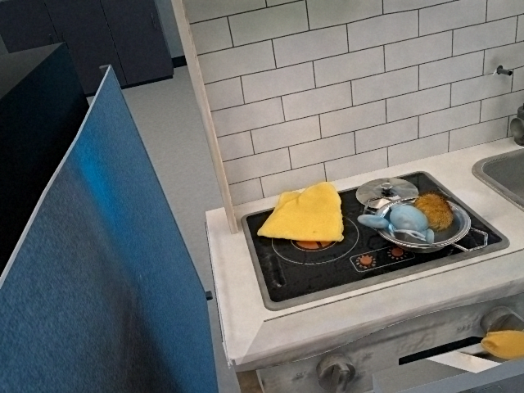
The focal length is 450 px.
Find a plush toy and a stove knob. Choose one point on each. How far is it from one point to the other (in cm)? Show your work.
Plush toy: pixel (438, 216), depth ~ 47.6 cm
Stove knob: pixel (334, 371), depth ~ 45.0 cm
Offset across the image ~ 19.2 cm
Depth offset = 47.6 - 45.0 = 2.6 cm
Straight-line distance = sqrt(offset across the image**2 + depth offset**2) = sqrt(19.2**2 + 2.6**2) = 19.4 cm
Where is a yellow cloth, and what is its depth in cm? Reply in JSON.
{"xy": [294, 211], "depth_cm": 58.5}
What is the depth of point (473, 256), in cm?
48.6
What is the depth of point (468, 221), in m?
0.485
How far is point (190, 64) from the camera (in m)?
0.489
